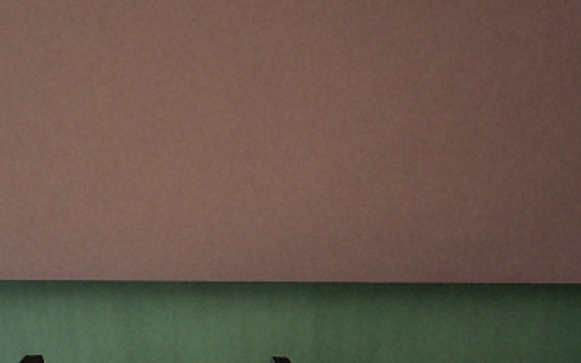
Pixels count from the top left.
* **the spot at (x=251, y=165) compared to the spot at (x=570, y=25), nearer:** spot at (x=251, y=165)
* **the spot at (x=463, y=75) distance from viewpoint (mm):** 191
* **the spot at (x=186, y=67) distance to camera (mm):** 160
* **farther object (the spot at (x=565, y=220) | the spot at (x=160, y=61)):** spot at (x=565, y=220)
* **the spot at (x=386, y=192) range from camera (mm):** 185
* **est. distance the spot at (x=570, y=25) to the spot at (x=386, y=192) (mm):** 88
